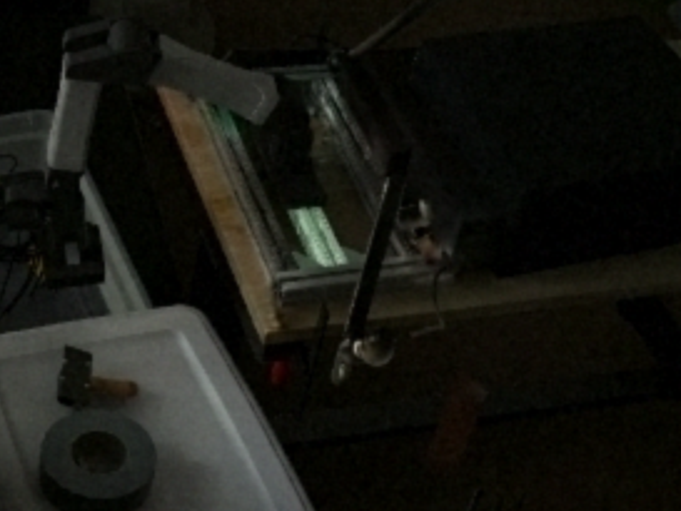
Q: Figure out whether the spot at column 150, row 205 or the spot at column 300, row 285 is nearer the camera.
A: The spot at column 300, row 285
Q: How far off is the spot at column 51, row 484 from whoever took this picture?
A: 1.94 m
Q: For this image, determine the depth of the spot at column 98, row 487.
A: 1.94 m
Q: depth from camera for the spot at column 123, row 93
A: 2.90 m
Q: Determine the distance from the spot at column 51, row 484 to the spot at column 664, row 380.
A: 1.57 m
